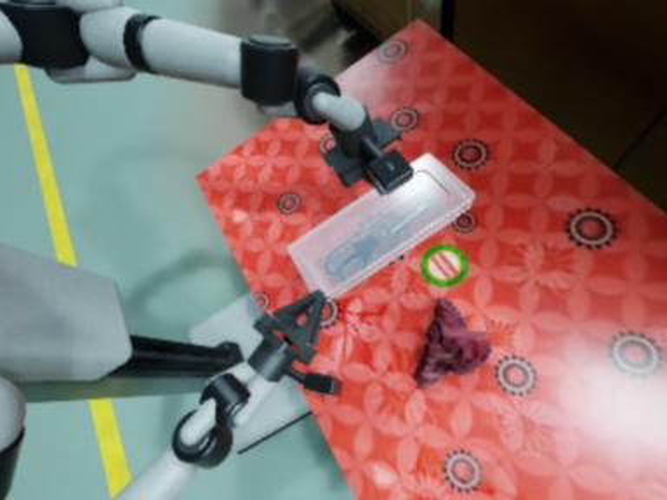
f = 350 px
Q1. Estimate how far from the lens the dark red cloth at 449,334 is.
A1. 51.2 cm

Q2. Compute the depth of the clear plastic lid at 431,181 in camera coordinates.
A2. 57.2 cm

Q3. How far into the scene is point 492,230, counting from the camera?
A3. 60.1 cm

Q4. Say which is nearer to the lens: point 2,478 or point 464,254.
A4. Point 2,478

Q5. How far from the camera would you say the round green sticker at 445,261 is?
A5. 60.1 cm

